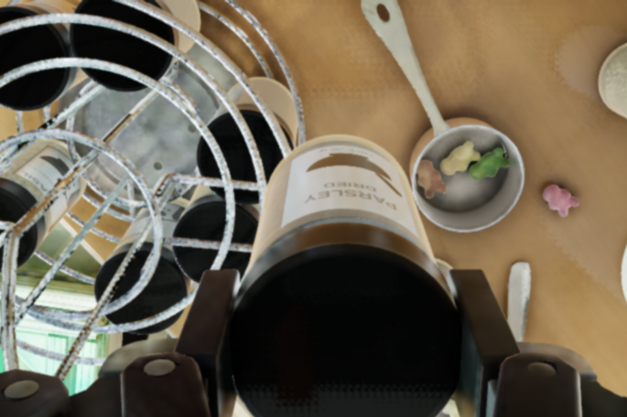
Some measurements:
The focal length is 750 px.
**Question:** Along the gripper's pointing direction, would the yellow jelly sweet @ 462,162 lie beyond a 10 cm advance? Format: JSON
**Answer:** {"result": true}

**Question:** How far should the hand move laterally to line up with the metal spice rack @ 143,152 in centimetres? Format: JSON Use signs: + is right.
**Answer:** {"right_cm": -10.7}

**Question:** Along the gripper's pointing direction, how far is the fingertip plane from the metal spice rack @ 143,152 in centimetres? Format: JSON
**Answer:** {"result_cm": 27.8}

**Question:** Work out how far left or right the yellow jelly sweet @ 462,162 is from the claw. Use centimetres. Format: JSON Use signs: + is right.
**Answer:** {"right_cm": 7.8}

